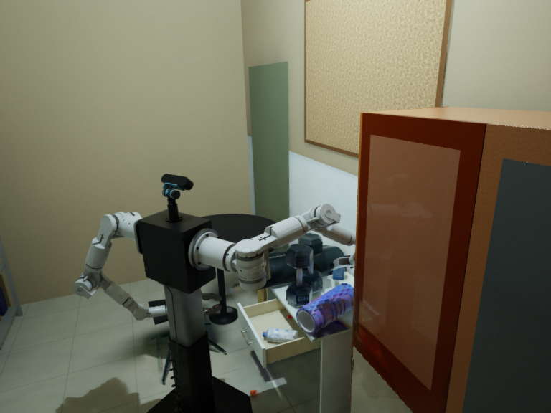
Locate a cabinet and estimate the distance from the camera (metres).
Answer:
[421,187], 1.059 metres

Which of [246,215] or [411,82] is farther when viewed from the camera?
[246,215]

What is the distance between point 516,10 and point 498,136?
0.623 meters

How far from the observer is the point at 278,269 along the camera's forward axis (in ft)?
7.142

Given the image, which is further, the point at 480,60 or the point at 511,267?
the point at 480,60

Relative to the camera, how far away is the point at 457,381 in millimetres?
1037

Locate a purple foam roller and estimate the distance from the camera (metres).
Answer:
(336, 306), 1.817 metres

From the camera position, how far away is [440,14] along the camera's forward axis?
1.403 meters

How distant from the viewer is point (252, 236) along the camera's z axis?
9.497 feet

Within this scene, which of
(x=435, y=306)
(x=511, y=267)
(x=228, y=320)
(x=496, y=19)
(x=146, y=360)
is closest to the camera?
(x=511, y=267)

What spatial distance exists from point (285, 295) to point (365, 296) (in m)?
0.753

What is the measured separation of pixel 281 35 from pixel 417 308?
7.492 feet

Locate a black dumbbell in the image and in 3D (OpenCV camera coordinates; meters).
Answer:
(296, 294), at (0.112, 0.466, 1.953)

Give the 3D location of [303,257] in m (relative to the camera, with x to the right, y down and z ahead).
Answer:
(0.142, 0.263, 1.889)

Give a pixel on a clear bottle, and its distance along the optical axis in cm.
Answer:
[280, 338], 187.3 cm

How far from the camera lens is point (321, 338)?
1.758m

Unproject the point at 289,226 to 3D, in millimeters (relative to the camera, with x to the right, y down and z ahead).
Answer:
(55, 80, 1449)

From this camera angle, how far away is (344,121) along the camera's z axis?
6.921ft

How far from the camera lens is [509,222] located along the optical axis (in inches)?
32.28

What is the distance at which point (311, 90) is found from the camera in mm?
2425

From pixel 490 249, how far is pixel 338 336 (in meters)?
1.096
